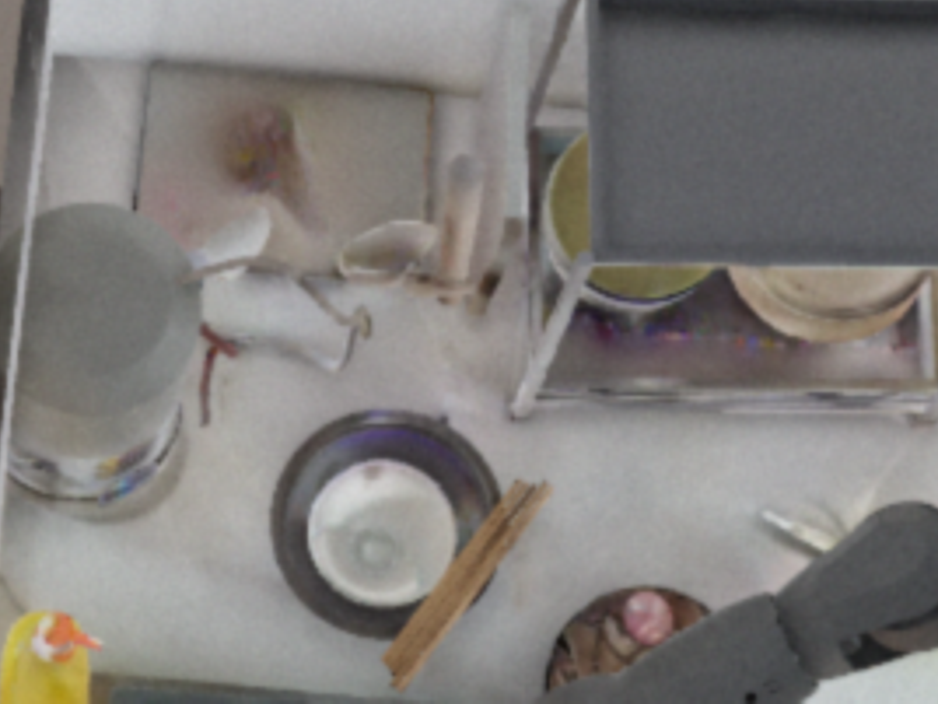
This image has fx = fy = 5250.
The physical width of the white bowl at (400, 551) comes out to 0.4 ft.
In camera coordinates, the metal rack at (932, 85) has a depth of 14.7 ft.
